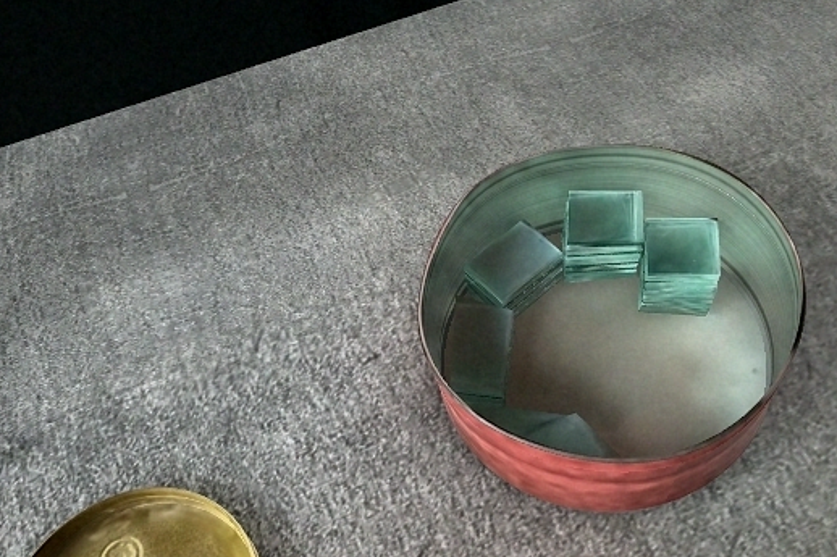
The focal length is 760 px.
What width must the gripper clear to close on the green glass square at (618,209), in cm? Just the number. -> 4.9
